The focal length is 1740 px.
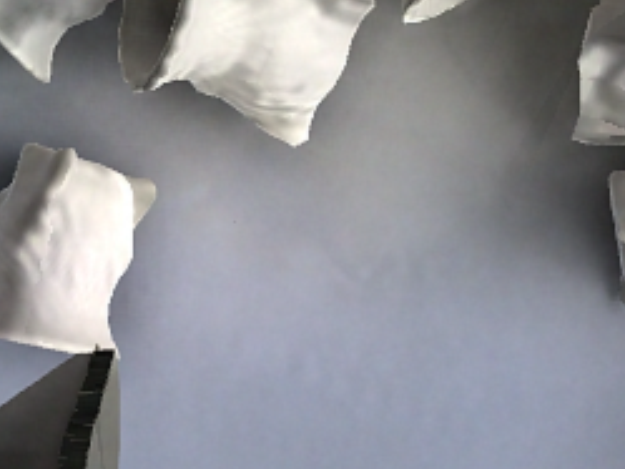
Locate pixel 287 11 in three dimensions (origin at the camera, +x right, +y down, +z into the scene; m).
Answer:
(-0.004, -0.032, 0.252)

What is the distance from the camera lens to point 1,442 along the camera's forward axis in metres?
0.103

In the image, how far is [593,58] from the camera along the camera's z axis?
25.6cm

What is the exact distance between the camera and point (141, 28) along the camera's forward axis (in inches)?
10.32

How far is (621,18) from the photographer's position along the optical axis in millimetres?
257

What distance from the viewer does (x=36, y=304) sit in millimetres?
258

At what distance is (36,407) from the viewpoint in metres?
0.113

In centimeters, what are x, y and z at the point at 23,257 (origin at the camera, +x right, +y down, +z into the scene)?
(-4.3, 0.3, 25.8)

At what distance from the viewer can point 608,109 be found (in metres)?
0.261

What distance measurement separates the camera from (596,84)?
0.845ft

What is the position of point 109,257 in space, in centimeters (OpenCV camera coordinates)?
(-3.1, 0.3, 26.1)

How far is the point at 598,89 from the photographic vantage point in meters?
0.258
